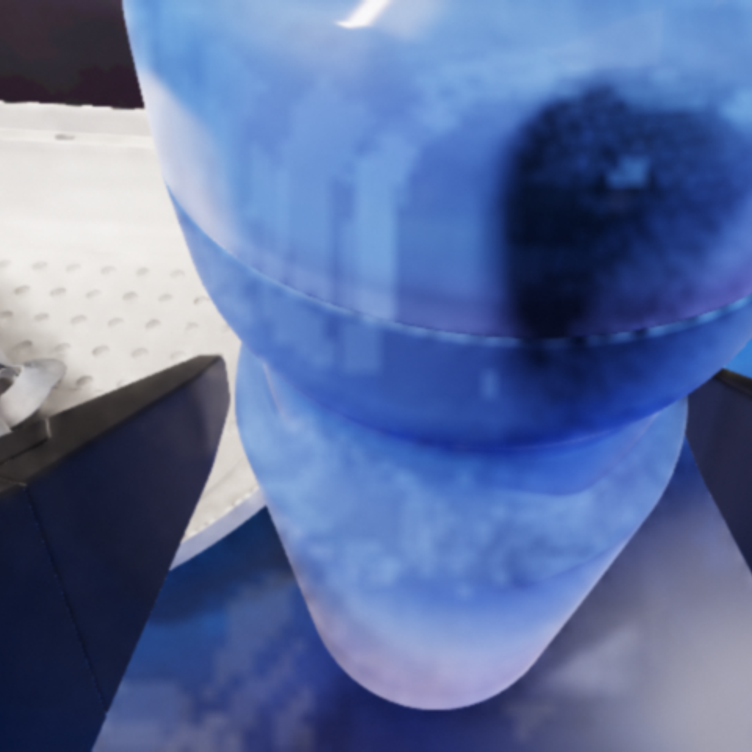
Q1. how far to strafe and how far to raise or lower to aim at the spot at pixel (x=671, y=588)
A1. right by 7.6 cm / down by 9.9 cm

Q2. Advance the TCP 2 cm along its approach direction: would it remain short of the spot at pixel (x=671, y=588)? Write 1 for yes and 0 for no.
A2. 1

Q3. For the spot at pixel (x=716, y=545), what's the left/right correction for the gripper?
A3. right by 9.5 cm

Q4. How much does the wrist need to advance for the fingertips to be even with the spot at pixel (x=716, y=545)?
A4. 5.3 cm

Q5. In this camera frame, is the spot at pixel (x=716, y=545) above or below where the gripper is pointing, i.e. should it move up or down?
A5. down

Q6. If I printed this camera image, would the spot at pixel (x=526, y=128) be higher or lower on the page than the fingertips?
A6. higher

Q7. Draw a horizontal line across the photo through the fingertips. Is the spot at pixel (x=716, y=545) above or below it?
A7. below

